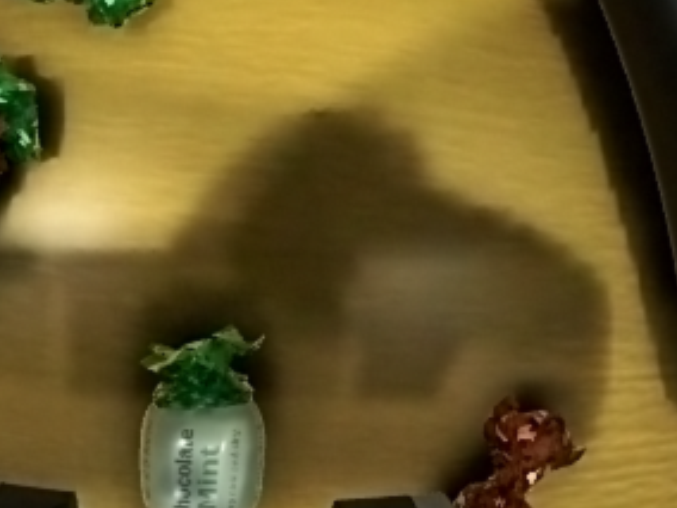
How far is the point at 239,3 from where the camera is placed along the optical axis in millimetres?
102

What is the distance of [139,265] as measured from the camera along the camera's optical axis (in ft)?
0.344

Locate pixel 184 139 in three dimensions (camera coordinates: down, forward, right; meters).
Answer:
(-0.018, 0.104, -0.024)

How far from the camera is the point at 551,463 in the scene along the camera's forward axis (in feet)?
0.366

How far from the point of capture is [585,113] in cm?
11.6

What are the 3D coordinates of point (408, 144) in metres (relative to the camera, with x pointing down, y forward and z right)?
(-0.018, 0.111, 0.012)

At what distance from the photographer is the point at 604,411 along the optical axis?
12.5 centimetres

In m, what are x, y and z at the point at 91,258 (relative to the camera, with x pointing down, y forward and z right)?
(0.001, 0.103, -0.040)

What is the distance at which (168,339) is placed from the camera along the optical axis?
107 millimetres

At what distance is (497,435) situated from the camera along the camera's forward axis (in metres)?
0.118

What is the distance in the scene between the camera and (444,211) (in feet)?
0.371

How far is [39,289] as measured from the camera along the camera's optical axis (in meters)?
0.102
